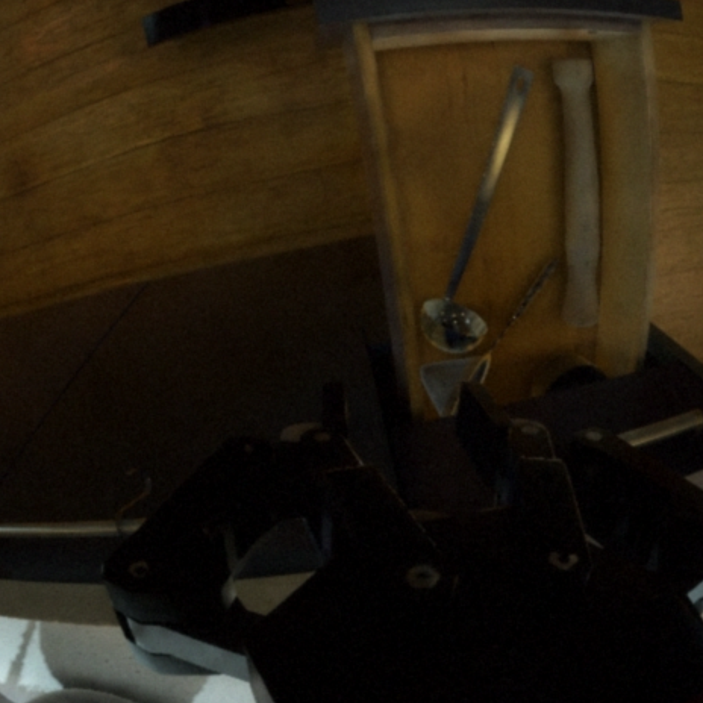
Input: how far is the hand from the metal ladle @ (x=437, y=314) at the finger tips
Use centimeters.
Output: 34.1cm
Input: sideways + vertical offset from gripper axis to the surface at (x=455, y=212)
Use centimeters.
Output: 10.4cm right, then 5.6cm up
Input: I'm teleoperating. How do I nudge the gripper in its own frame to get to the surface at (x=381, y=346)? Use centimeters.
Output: 4.2cm right, then 10.4cm down, then 37.6cm forward
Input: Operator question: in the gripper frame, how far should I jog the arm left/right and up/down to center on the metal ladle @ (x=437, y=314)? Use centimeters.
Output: 9.4cm right, then 5.1cm down
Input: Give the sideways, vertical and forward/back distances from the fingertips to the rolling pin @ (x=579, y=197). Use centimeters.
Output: 22.4cm right, then 8.2cm up, then 27.5cm forward
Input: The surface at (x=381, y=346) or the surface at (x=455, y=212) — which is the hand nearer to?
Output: the surface at (x=455, y=212)
